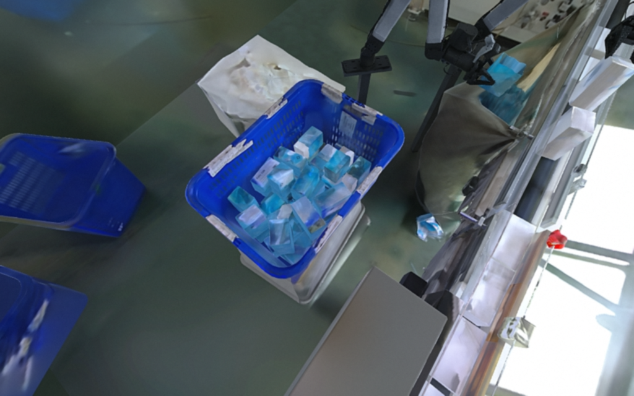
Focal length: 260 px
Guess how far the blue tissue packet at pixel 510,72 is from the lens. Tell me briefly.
In camera coordinates, the blue tissue packet at pixel 510,72 has a depth of 35.3 inches.
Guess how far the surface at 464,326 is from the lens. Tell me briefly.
In camera coordinates, the surface at 464,326 has a depth of 23.9 inches.
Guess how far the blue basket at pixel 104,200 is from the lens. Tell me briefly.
In camera coordinates, the blue basket at pixel 104,200 has a depth of 56.2 inches.
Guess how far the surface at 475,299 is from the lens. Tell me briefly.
In camera coordinates, the surface at 475,299 has a depth of 24.7 inches.
